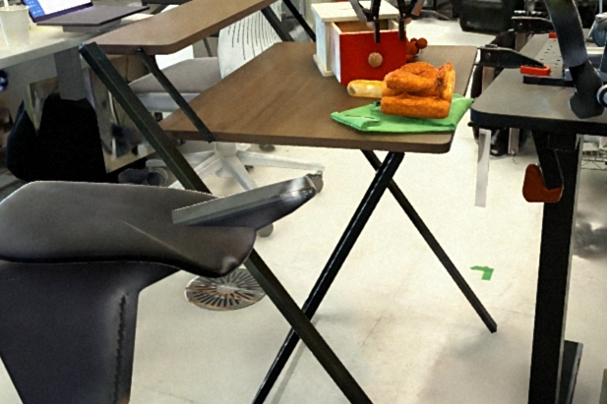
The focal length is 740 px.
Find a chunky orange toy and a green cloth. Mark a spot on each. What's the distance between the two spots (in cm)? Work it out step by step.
Chunky orange toy: at (425, 87), depth ≈ 106.5 cm
Green cloth: at (358, 117), depth ≈ 108.4 cm
Gap across the image ≈ 10.4 cm
Depth gap = 108.4 - 106.5 = 1.9 cm
Distance = sqrt(gap across the image^2 + depth gap^2) = sqrt(10.4^2 + 1.9^2) = 10.6 cm
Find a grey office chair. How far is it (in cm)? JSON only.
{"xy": [66, 294], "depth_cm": 59.2}
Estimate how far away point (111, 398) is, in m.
0.635
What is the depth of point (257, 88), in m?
1.305
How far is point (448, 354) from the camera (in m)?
1.748
